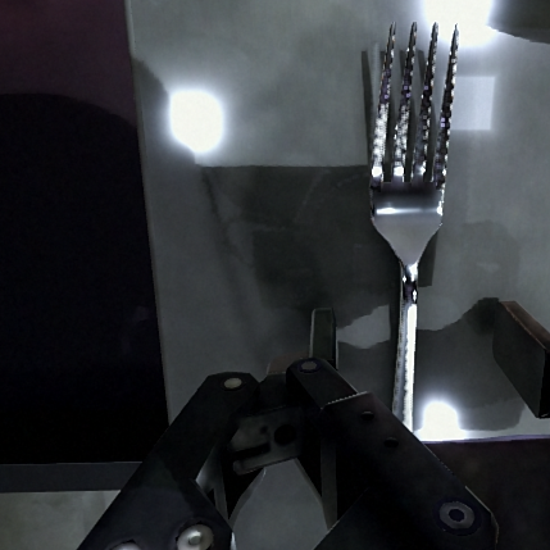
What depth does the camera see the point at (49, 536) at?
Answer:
142.6 centimeters
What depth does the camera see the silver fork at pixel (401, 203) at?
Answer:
15.9 centimeters
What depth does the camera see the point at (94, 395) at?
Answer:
33.5 centimeters
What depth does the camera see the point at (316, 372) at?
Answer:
12.0 centimeters
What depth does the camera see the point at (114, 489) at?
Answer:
29.3 centimeters
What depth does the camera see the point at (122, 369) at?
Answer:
32.7 centimeters
